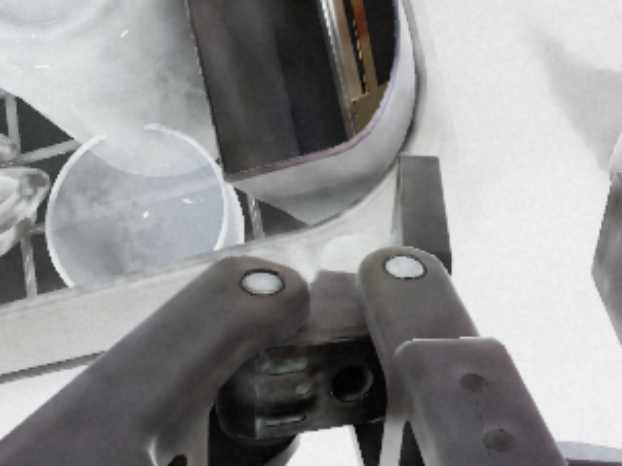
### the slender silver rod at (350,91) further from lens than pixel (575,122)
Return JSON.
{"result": false}

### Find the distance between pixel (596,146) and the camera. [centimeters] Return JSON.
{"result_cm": 38.3}

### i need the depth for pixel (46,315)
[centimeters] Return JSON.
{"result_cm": 29.5}

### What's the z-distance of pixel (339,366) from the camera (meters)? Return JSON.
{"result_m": 0.120}

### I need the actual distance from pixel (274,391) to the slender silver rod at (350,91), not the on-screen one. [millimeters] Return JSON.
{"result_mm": 195}

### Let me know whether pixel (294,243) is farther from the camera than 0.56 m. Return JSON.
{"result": false}

